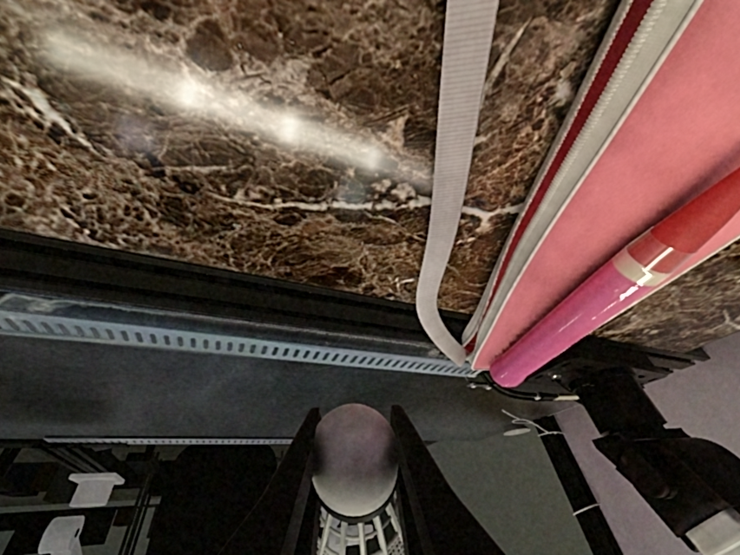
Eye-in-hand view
camera proximity the white shuttlecock near (369, 484) vs the pink badminton racket near (569, 328):
The white shuttlecock
range to point (446, 295):
25.5 centimetres
point (668, 5)-point (167, 549) closer to camera:
Point (668, 5)
camera-nearest of point (174, 342) and point (317, 205):
Point (317, 205)
